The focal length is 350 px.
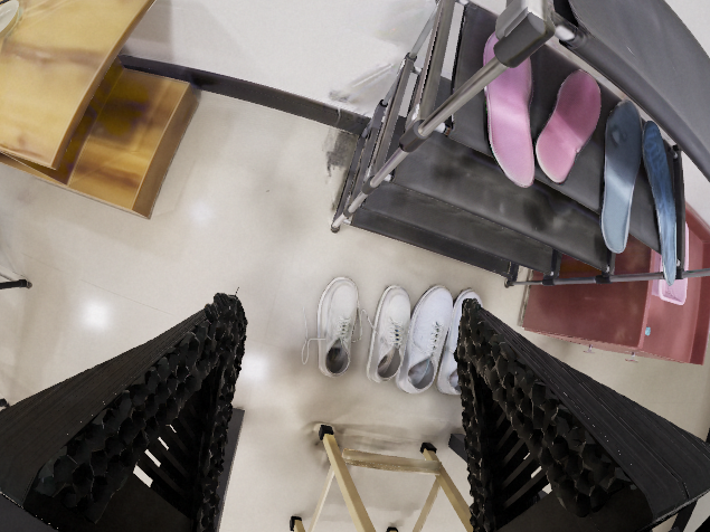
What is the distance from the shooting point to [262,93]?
77.9 centimetres

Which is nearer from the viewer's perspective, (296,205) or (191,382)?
(191,382)

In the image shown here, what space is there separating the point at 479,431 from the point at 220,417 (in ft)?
0.217

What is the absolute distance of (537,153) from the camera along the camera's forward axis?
1.136 ft

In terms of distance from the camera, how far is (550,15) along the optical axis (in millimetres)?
148

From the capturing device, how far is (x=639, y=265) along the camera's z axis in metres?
0.585

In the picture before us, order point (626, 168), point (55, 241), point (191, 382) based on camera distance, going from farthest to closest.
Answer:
point (55, 241), point (626, 168), point (191, 382)

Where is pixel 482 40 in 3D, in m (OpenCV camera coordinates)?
(0.161, -0.285, 0.360)

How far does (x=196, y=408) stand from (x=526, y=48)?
23.3cm

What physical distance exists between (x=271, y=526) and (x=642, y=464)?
108.8 cm

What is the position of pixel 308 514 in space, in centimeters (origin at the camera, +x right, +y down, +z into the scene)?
(-13.6, 70.8, 81.8)

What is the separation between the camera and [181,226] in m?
0.788

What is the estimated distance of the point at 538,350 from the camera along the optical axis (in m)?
0.064

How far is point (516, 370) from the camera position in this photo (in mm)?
62

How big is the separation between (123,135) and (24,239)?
0.456 metres

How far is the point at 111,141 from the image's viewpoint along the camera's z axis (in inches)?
25.76

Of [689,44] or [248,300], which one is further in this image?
[248,300]
